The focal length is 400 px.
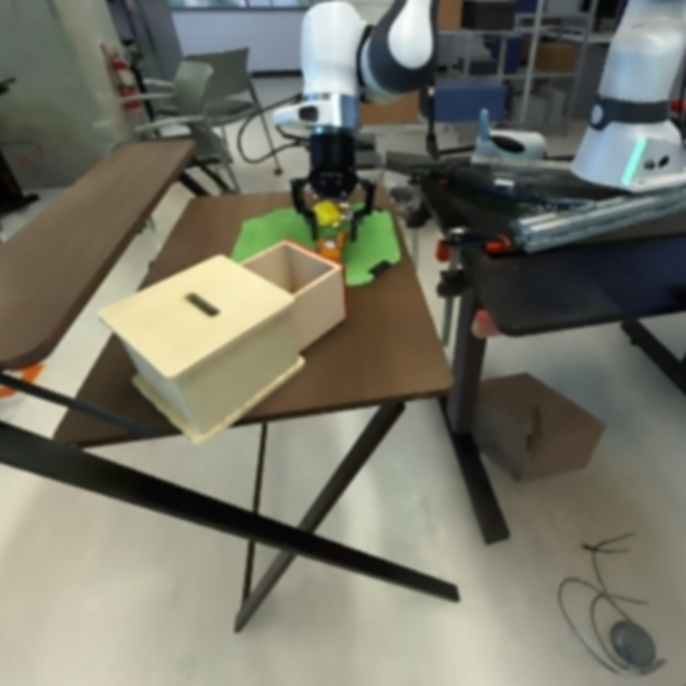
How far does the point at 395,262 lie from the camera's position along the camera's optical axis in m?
0.69

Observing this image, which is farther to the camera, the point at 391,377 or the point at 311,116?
the point at 311,116

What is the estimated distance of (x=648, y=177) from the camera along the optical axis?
61.8 cm

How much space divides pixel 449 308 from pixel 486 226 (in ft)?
0.53

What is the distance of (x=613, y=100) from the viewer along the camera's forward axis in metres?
0.56

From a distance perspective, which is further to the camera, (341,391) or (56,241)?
(56,241)

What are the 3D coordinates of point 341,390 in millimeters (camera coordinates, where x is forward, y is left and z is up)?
(512, -1, -53)

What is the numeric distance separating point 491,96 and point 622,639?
1961 millimetres

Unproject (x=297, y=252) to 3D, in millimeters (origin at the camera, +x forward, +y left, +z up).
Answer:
(575, 62, 132)

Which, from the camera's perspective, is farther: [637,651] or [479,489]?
[479,489]

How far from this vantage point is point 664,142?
0.57 metres

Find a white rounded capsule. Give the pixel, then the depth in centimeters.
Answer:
(526, 144), 78.1 centimeters

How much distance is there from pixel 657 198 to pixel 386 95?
51.7 cm

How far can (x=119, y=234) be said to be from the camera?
0.57m

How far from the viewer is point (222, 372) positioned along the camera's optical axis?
1.484 ft

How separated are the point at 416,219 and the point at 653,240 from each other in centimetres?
45.8

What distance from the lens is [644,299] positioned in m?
0.51

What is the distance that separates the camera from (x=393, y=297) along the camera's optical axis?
628 mm

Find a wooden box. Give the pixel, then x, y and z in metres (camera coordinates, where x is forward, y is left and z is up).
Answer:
(208, 353), at (0.418, 0.124, -0.005)
